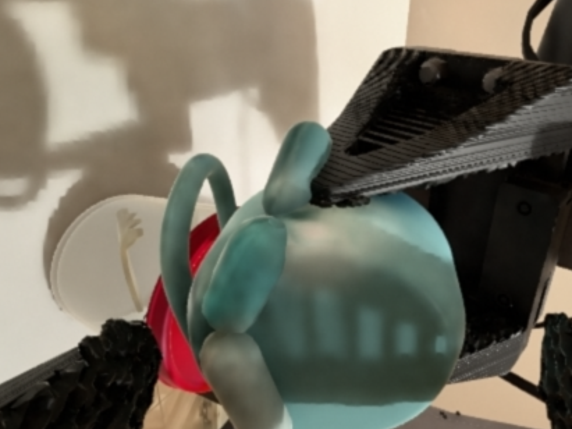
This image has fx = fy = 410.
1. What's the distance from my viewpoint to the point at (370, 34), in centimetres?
49.5 centimetres
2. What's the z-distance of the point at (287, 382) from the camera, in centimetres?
9.2 centimetres
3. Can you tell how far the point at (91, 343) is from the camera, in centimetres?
8.2 centimetres
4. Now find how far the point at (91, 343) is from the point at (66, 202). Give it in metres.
0.180 metres
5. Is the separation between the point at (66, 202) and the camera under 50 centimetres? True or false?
true
